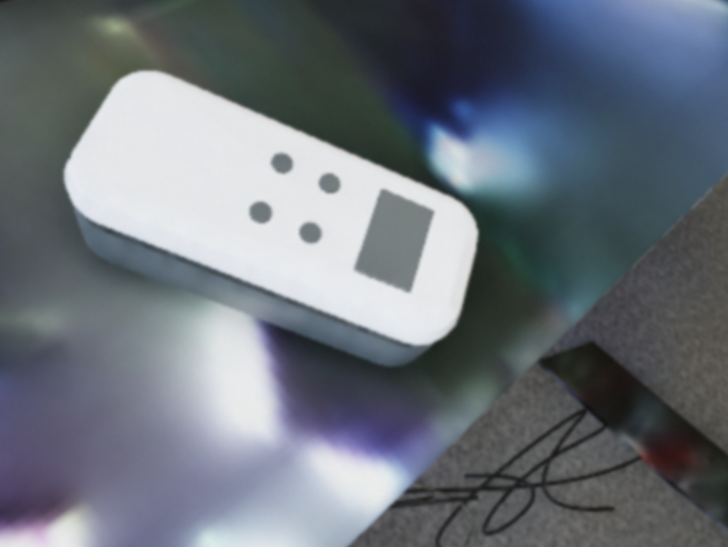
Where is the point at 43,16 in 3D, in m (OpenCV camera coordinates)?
(-0.077, -0.061, 0.149)

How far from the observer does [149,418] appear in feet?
0.39

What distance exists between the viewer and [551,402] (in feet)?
3.25

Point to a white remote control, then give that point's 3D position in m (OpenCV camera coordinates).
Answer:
[340,269], at (-0.004, 0.000, 0.113)

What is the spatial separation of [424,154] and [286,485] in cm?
9.4

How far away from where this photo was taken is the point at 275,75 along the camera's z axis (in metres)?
0.16

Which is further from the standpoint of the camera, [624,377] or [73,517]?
[624,377]

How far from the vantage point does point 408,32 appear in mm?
181

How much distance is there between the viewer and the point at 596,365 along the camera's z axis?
1031mm

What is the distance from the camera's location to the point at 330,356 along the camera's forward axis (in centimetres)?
13.4

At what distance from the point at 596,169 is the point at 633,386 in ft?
3.20

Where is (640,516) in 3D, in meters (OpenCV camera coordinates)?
(0.456, 0.403, 0.952)

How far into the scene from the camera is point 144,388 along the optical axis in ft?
0.39

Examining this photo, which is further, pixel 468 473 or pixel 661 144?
pixel 468 473

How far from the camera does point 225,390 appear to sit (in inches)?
4.90

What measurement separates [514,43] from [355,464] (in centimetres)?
14.0

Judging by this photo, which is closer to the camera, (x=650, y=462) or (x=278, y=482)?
(x=278, y=482)

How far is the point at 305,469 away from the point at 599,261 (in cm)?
10.0
